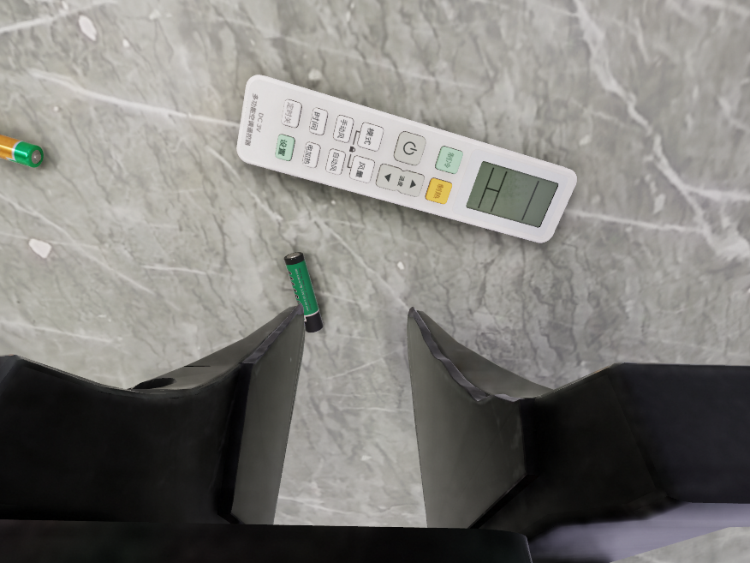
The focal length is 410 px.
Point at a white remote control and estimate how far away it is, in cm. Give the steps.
Position in the image: (354, 134)
Edge pixels: (241, 115), (563, 211)
Size in pixels = √((563 - 241)² + (211 - 115)²) = 336 px
Physical size ≈ 14.8 cm
Distance = focal length × physical size / size in pixels = 410 × 14.8 / 336 = 18.1 cm
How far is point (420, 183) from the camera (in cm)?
18.2
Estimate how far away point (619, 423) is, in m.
0.033
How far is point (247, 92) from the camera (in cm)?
16.7
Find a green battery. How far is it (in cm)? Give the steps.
Position in the image: (302, 295)
Edge pixels: (292, 252), (316, 331)
Size in pixels = √((316 - 292)² + (331 - 252)²) = 83 px
Physical size ≈ 4.4 cm
Distance = focal length × physical size / size in pixels = 410 × 4.4 / 83 = 21.7 cm
